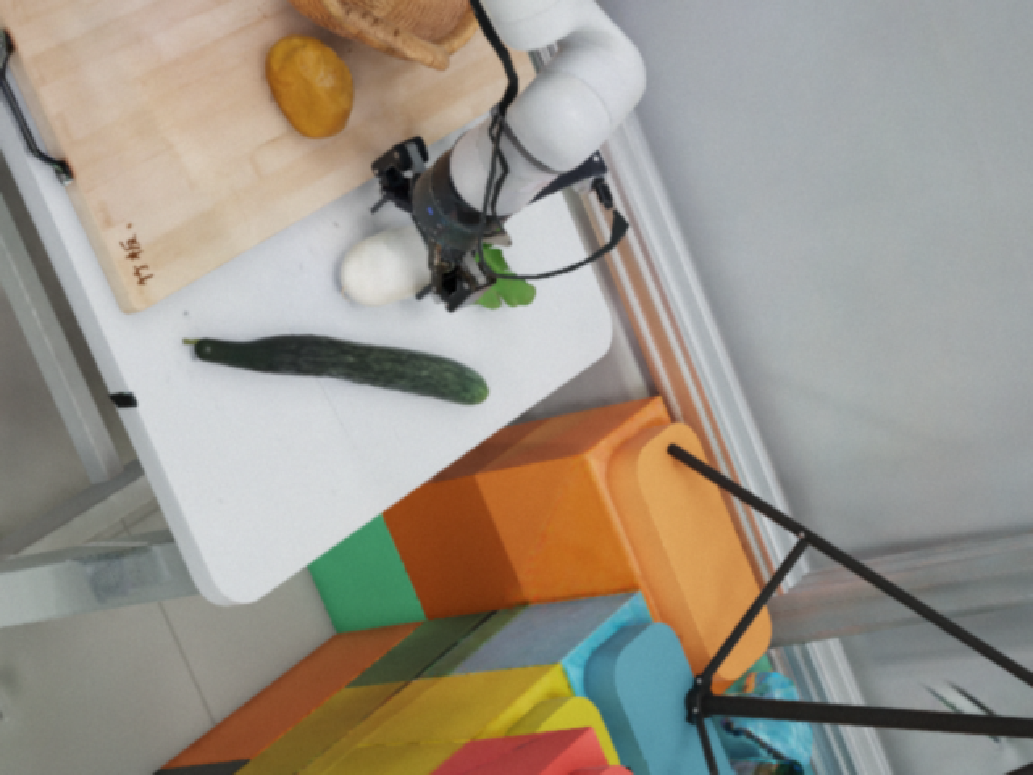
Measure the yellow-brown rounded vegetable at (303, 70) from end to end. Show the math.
Real size ≈ 9.3 cm
Endpoints: (286, 35), (336, 135)
Apparent size = √((336 − 286)² + (135 − 35)²) = 112 px
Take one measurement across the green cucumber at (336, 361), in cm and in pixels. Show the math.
Real size ≈ 3.3 cm
Endpoints: (334, 377), (340, 339)
Apparent size = √((340 − 334)² + (377 − 339)²) = 38 px
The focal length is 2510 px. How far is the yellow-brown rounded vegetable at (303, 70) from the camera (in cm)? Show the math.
Distance from the camera = focal length × real size ÷ apparent size = 2510 × 9.3 ÷ 112 = 208.4 cm
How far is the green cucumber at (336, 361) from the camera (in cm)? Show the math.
Distance from the camera = focal length × real size ÷ apparent size = 2510 × 3.3 ÷ 38 = 218.0 cm
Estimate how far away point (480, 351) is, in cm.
229.3
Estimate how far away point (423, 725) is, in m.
2.44
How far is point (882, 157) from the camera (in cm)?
247.8
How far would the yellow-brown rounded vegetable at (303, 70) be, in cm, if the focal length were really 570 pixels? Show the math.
Distance from the camera = focal length × real size ÷ apparent size = 570 × 9.3 ÷ 112 = 47.3 cm
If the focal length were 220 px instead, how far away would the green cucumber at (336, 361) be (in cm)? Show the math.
Distance from the camera = focal length × real size ÷ apparent size = 220 × 3.3 ÷ 38 = 19.1 cm
